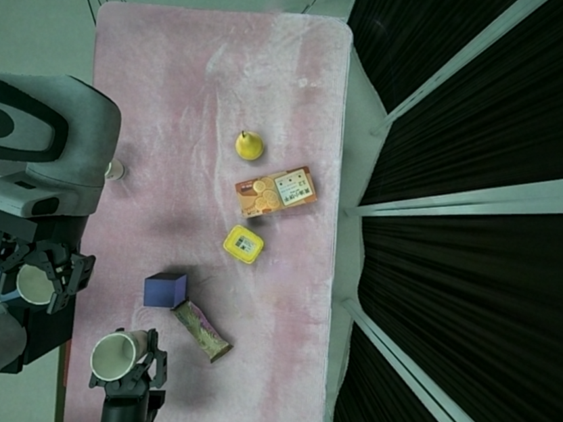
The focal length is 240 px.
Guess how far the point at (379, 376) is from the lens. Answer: 860 mm
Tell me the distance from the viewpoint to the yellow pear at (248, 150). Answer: 629 mm
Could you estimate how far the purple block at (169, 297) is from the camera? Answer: 595 mm
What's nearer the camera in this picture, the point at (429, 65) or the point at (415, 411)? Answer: The point at (415, 411)
